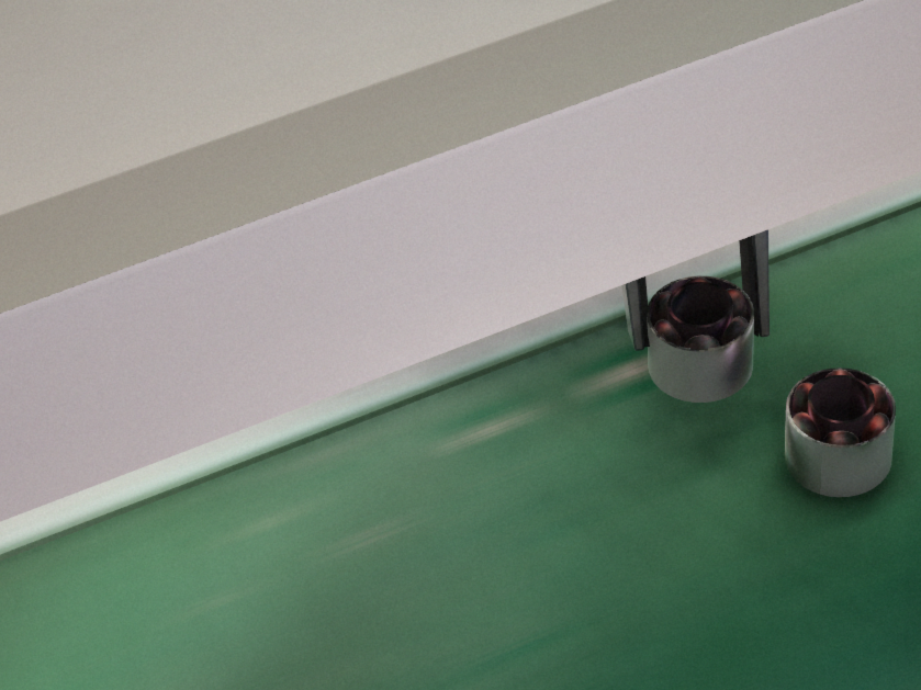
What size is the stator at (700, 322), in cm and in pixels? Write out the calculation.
Real size ≈ 5.4 cm
Edges: (700, 275), (700, 402)
Size in the image = 402 - 275 = 127 px
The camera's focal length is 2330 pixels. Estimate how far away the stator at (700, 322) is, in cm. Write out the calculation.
Depth = focal length × real size / size in the image = 2330 × 5.4 / 127 = 99.1 cm
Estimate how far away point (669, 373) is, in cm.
98.7
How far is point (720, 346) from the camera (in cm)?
97.0
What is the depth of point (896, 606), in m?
0.940
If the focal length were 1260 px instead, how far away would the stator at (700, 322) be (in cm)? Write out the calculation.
Depth = focal length × real size / size in the image = 1260 × 5.4 / 127 = 53.6 cm
